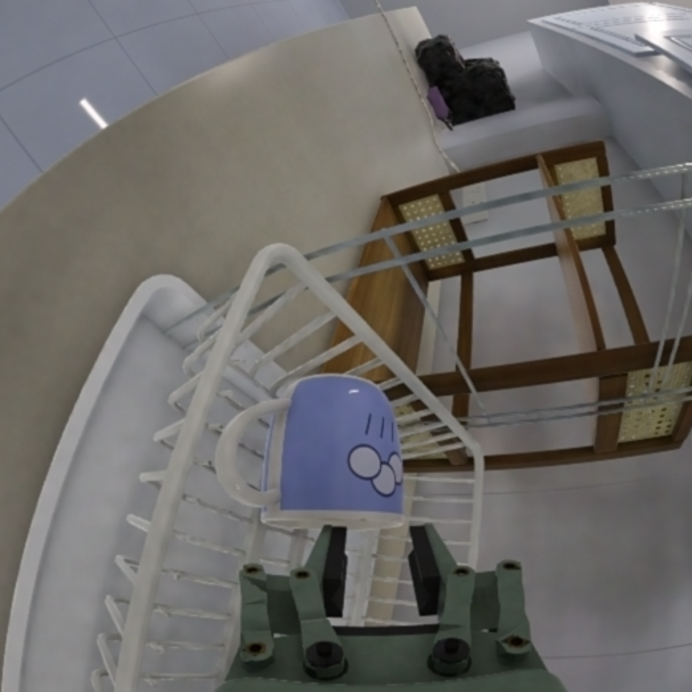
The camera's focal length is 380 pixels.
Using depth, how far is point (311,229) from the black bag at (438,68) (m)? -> about 1.191 m
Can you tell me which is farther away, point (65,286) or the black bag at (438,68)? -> the black bag at (438,68)
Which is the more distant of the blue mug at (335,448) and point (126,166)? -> point (126,166)
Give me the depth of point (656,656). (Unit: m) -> about 0.234 m
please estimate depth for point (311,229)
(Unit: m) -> about 0.425 m
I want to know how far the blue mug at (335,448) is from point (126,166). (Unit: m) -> about 0.240 m
